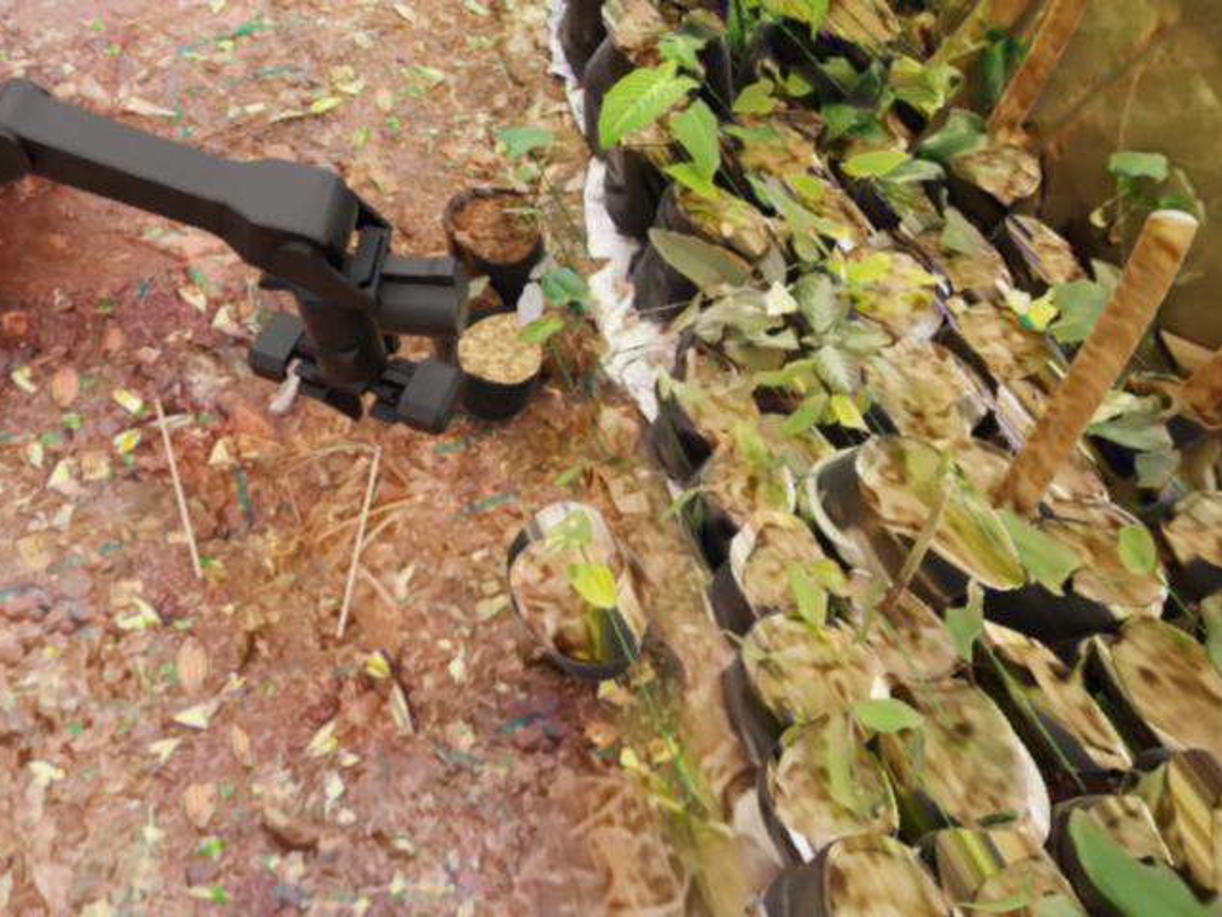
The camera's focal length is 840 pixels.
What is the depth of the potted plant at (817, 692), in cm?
67.8
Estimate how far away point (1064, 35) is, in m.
0.868
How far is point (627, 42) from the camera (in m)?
1.002
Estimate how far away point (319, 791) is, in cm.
76.9
